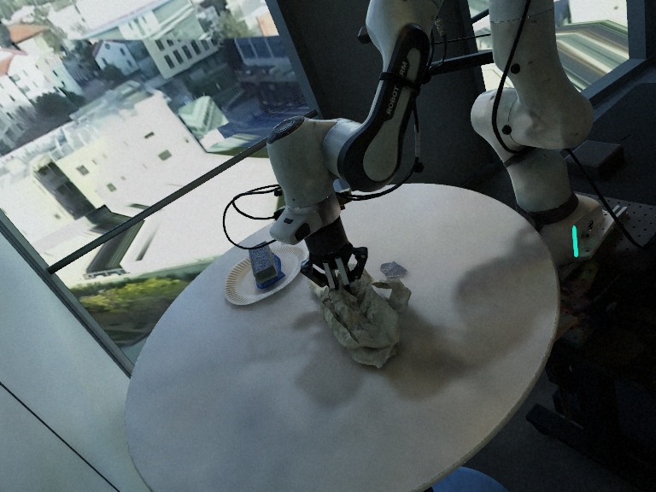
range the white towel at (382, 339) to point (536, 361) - 25.0 centimeters.
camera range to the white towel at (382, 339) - 88.5 centimeters.
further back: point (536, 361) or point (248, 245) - Point (248, 245).
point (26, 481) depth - 102.1 centimeters.
